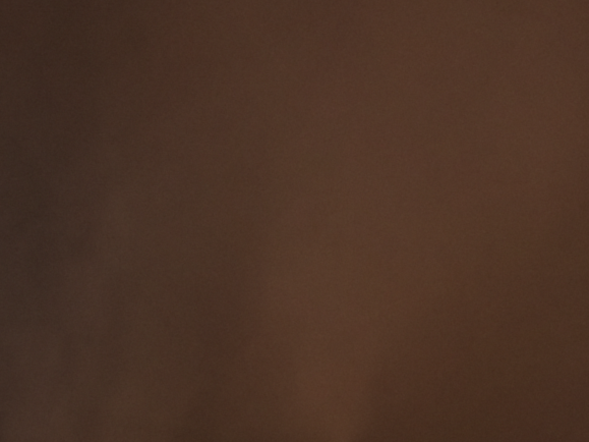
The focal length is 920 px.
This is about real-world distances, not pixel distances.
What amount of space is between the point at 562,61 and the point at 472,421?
0.277 feet

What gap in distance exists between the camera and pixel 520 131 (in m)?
0.213

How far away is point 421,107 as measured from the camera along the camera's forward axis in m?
0.215

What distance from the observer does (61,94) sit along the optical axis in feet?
0.727

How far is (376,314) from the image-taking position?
0.705ft

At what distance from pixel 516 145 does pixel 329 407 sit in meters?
0.074

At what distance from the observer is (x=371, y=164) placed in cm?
21.6

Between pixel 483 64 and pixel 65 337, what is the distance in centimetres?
11.8

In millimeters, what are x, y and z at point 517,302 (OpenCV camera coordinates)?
(51, 19, 212)

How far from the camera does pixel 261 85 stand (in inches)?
8.58

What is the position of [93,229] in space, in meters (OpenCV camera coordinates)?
(-0.048, 0.002, 0.220)

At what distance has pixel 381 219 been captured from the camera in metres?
0.215

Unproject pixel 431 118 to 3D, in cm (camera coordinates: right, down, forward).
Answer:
(3.2, -2.4, 21.5)

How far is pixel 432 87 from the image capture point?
21.5cm

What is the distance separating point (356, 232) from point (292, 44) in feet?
0.153

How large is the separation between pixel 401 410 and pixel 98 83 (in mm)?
106

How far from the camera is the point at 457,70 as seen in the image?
0.214m
